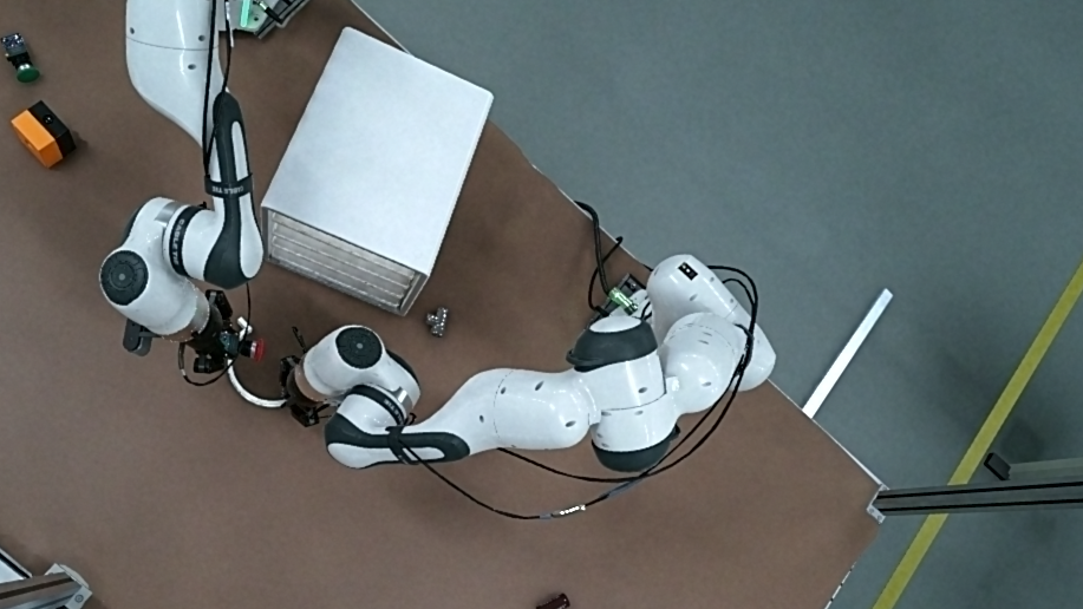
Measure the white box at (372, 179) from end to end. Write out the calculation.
Physical size ≈ 43.6 cm
Edge pixels: (324, 284), (427, 62)
Size in the image = √((427 − 324)² + (284 − 62)²) = 245 px
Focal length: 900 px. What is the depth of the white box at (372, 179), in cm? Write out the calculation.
Distance = focal length × physical size / size in the image = 900 × 43.6 / 245 = 160.2 cm
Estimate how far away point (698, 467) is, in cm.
184.8
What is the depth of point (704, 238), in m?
2.817
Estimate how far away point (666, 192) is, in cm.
280.9
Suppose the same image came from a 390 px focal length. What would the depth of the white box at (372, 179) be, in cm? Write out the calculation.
Distance = focal length × physical size / size in the image = 390 × 43.6 / 245 = 69.4 cm
